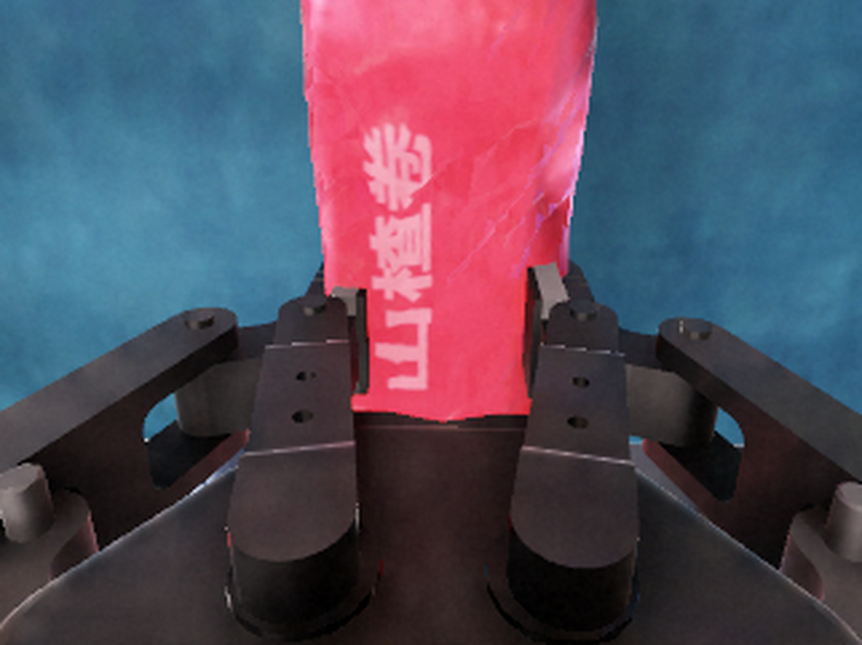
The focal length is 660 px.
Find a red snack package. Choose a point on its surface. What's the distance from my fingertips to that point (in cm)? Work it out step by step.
Where the fingertips would meet: pixel (451, 284), depth: about 15.7 cm
Red snack package: pixel (437, 239), depth: about 12.4 cm
Ahead = object depth - fingertip depth = 12.4 - 15.7 = -3.3 cm
Right of the fingertips: about -0.2 cm
Down from the fingertips: about -1.1 cm
Straight-line distance = sqrt(ahead^2 + right^2 + down^2) = sqrt((-3.3)^2 + (-0.2)^2 + (-1.1)^2) = 3.5 cm
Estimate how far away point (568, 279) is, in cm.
14.3
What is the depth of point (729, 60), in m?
0.199
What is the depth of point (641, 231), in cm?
22.6
